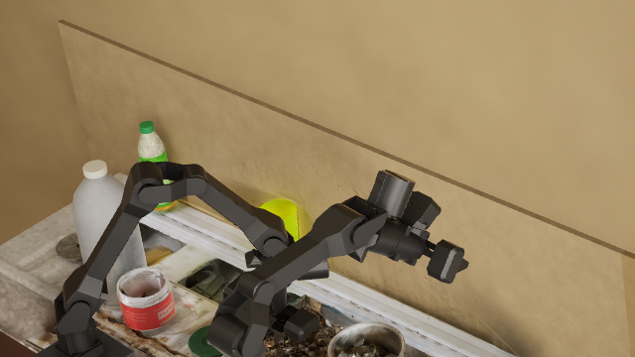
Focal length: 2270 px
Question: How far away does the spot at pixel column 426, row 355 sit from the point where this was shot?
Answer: Roughly 4.10 m.

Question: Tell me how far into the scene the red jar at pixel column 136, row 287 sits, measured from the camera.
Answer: Roughly 4.40 m.

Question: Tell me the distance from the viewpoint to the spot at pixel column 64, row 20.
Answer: Roughly 4.75 m.

